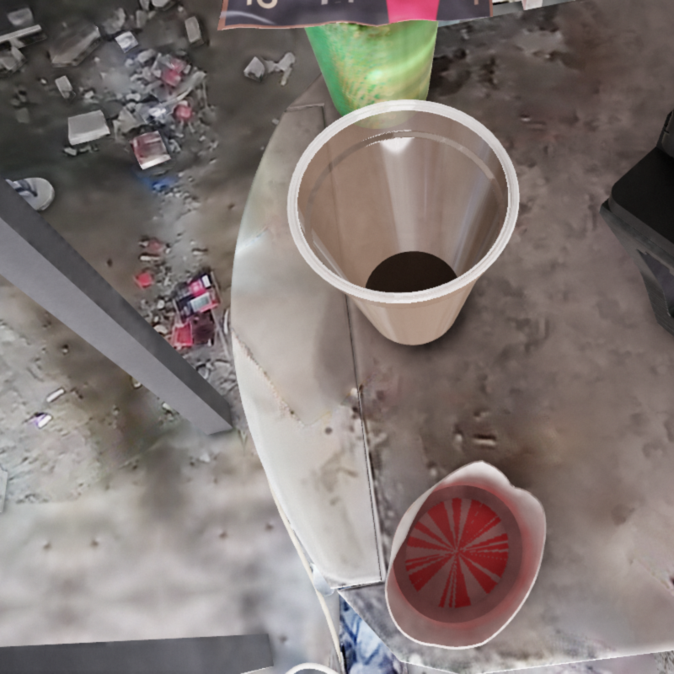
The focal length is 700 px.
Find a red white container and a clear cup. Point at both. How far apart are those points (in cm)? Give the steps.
Red white container: pixel (473, 591), depth ≈ 26.4 cm
Clear cup: pixel (373, 193), depth ≈ 26.8 cm
Difference in the image plane ≈ 15.5 cm
Depth difference = 26.8 − 26.4 = 0.4 cm
Straight-line distance = √(difference in the image plane² + depth difference²) = √(15.5² + 0.4²) = 15.5 cm
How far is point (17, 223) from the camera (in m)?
0.73
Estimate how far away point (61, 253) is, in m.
0.83
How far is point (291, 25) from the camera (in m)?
0.25
